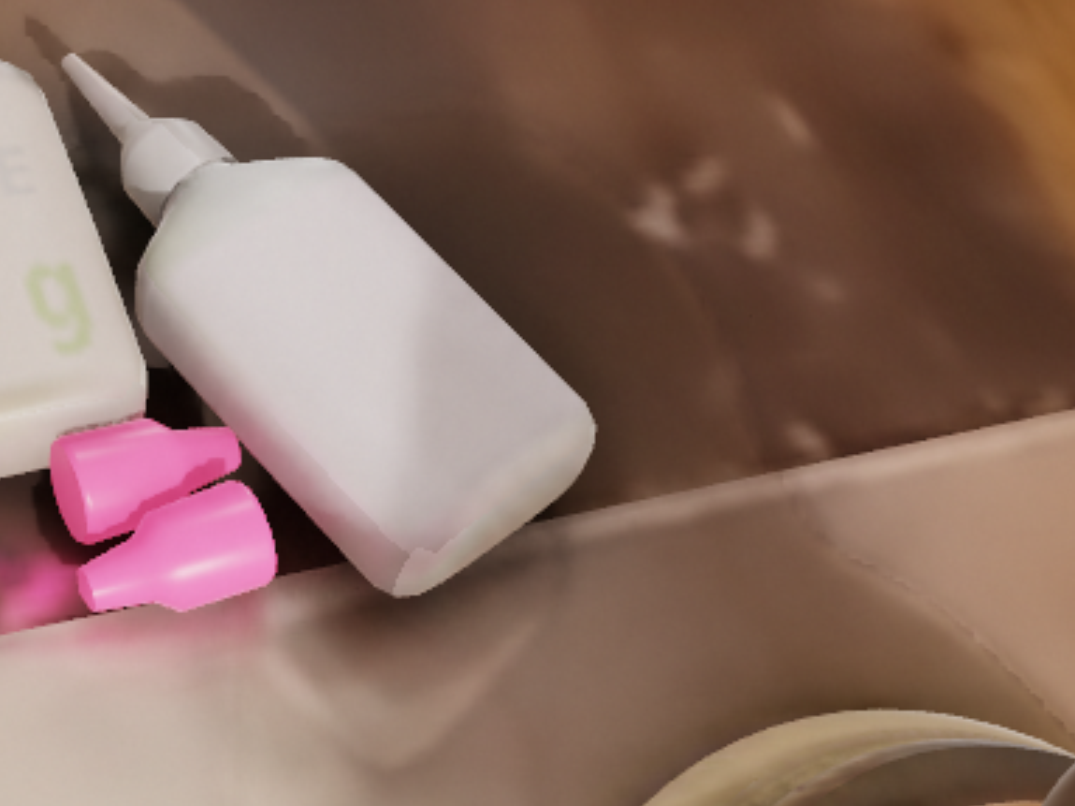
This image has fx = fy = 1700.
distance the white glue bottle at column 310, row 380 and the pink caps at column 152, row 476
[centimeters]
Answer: 2.5 cm
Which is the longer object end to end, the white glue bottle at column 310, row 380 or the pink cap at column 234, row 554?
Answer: It'd be the white glue bottle.
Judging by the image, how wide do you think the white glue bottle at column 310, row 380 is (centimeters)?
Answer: Looks like 4.0 cm.
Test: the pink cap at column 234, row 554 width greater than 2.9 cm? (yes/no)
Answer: No
